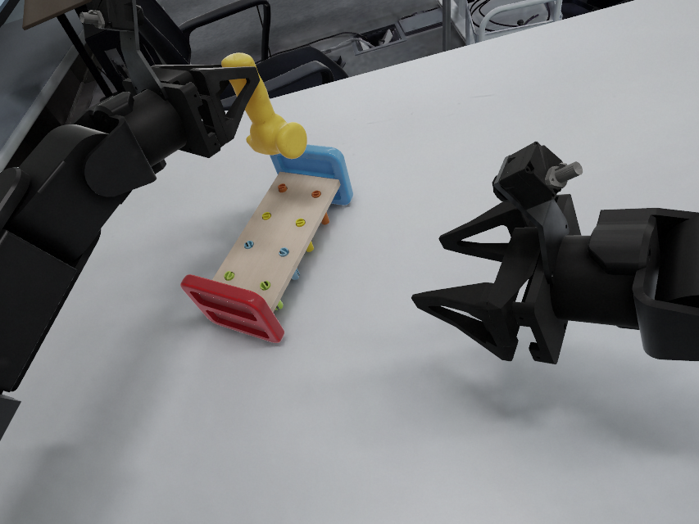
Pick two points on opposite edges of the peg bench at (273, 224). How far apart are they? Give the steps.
Real span ≈ 25.1 cm
Opposite edges: (223, 326), (314, 144)
Span in pixels = √((314 − 223)² + (326 − 144)²) = 203 px
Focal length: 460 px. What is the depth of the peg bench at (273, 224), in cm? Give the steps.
Depth = focal length × real span / span in pixels = 460 × 25.1 / 203 = 56.9 cm
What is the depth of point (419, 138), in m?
0.68
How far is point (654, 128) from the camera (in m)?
0.59
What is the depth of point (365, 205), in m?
0.63
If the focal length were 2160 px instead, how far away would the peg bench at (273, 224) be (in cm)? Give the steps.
Depth = focal length × real span / span in pixels = 2160 × 25.1 / 203 = 267.1 cm
